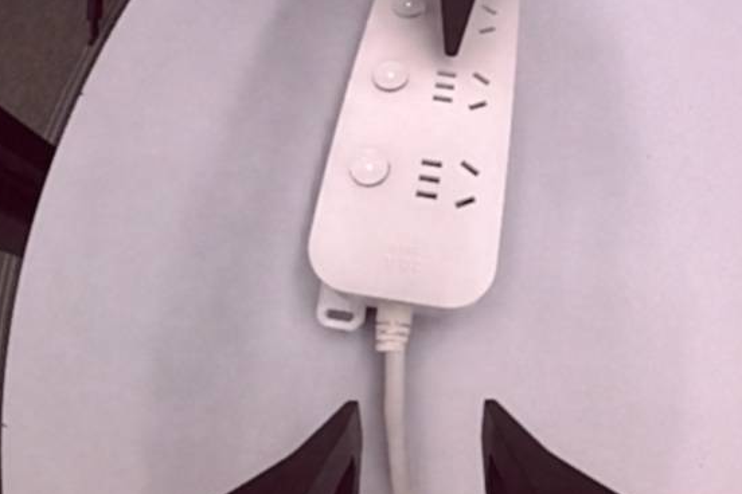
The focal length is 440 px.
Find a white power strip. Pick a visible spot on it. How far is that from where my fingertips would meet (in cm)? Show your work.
Where the fingertips would meet: pixel (421, 418), depth ≈ 11.0 cm
White power strip: pixel (445, 128), depth ≈ 16.6 cm
Forward = object depth − fingertip depth = 16.6 − 11.0 = 5.6 cm
Right of the fingertips ≈ 0.8 cm
Down from the fingertips ≈ -9.1 cm
Straight-line distance = √(forward² + right² + down²) = √(5.6² + 0.8² + (-9.1)²) = 10.7 cm
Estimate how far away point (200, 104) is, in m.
0.20
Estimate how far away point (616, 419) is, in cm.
17.2
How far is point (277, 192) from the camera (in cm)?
19.0
